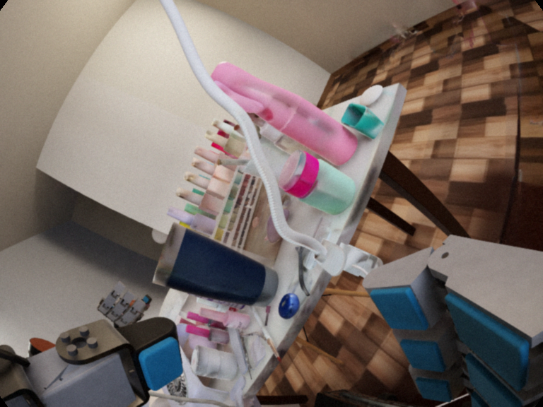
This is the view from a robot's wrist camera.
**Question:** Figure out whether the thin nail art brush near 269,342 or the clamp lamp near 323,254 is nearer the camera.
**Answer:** That would be the clamp lamp.

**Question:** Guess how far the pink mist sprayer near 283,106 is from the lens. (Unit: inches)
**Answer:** Its depth is about 9.8 inches.

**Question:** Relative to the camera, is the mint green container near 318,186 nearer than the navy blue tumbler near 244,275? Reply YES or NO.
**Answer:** YES

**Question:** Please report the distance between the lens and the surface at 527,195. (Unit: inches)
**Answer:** The depth is 17.9 inches.

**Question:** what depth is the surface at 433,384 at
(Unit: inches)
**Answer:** 2.5 inches or so.

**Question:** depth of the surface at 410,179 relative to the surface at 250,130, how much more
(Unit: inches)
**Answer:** Estimated 7.6 inches.

